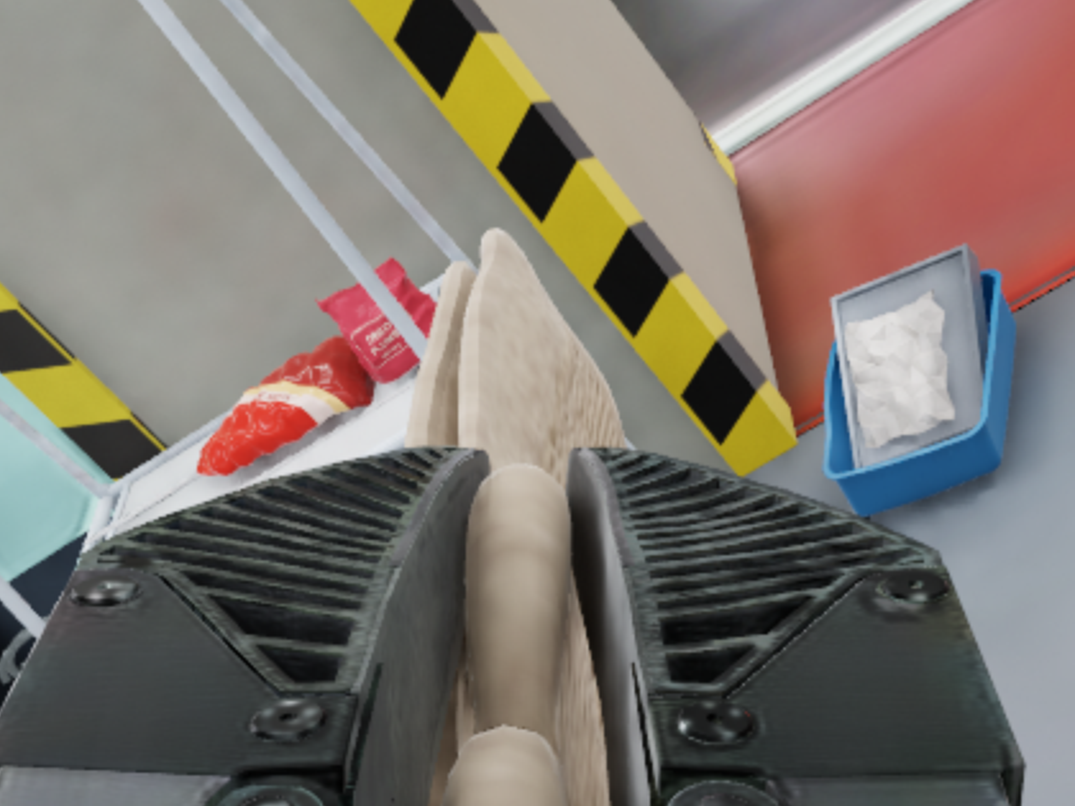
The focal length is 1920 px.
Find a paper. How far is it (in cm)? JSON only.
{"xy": [894, 395], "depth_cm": 214.6}
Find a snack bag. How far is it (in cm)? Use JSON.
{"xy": [282, 423], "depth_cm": 202.5}
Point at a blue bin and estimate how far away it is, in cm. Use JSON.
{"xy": [925, 482], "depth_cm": 208.8}
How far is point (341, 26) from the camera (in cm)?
204.6
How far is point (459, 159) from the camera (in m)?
2.135
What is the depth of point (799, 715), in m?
0.131
